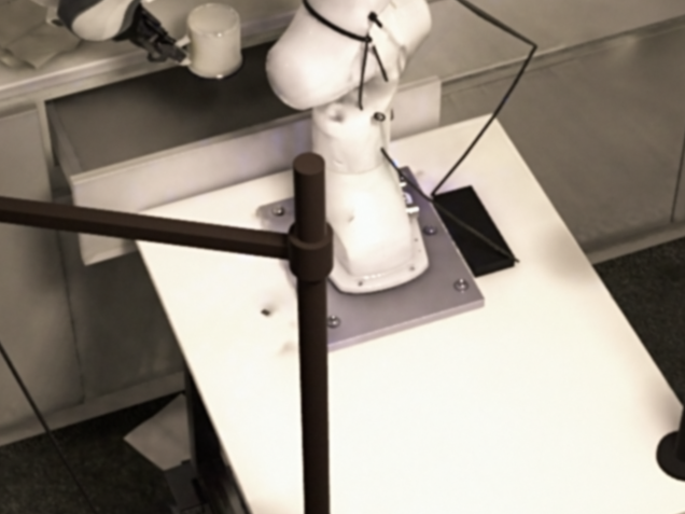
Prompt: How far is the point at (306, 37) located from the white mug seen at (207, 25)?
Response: 36 centimetres

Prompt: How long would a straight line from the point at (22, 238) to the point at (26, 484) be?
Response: 58 centimetres

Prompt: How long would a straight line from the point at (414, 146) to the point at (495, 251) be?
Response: 28 centimetres

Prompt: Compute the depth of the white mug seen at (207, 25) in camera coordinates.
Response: 283 centimetres

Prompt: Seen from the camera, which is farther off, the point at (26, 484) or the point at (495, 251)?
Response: the point at (26, 484)

